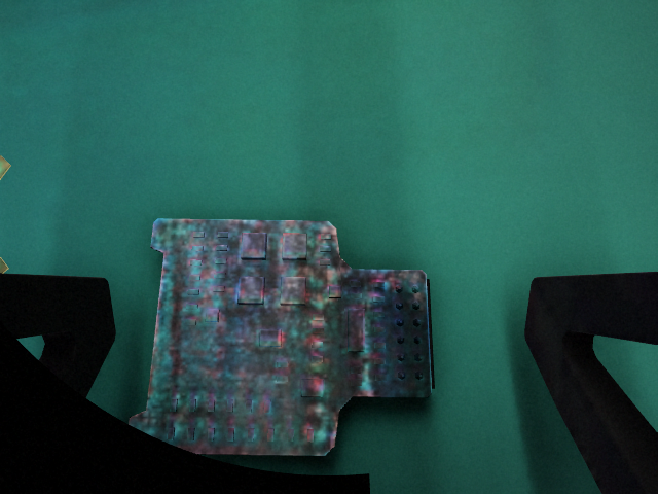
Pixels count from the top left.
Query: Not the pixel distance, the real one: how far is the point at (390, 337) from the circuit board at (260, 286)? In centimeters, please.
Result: Close to 3.3 centimeters.
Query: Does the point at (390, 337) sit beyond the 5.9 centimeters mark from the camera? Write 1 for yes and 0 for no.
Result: 1
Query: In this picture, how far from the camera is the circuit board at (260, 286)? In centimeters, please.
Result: The circuit board at (260, 286) sits about 10.3 centimeters away.
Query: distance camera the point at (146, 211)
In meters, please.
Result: I'd say 0.117 meters.
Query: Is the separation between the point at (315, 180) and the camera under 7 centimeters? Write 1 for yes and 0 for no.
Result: 0
